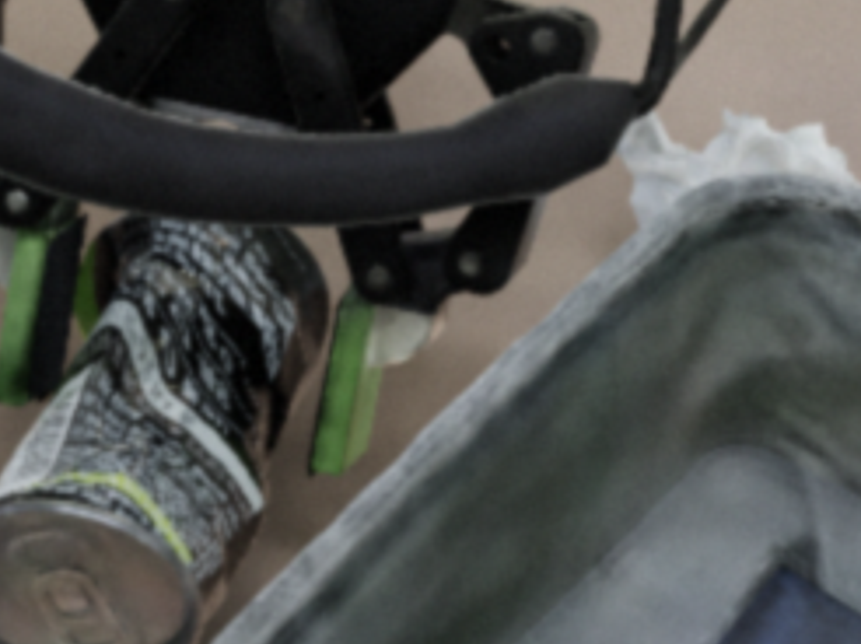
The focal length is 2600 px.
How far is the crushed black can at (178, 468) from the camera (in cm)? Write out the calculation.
Real size ≈ 4.8 cm
Endpoints: (49, 403), (265, 512)
Size in pixels = sqrt((265 - 49)^2 + (512 - 403)^2) = 242 px
Distance from the camera = focal length * real size / size in pixels = 2600 * 4.8 / 242 = 51.6 cm
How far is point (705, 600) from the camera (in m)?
0.533
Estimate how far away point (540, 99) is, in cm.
50.9
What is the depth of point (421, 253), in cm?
53.4
